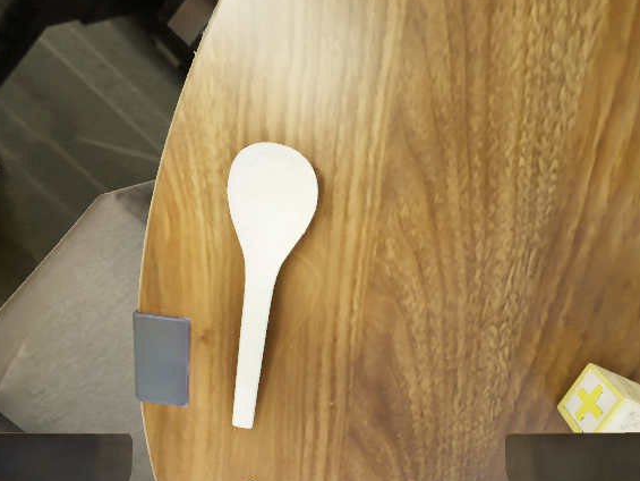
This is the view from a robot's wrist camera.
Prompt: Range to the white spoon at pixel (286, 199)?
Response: ~183 mm

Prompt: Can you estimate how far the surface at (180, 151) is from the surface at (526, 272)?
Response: ~160 mm

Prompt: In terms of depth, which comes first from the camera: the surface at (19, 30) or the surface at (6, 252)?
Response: the surface at (19, 30)

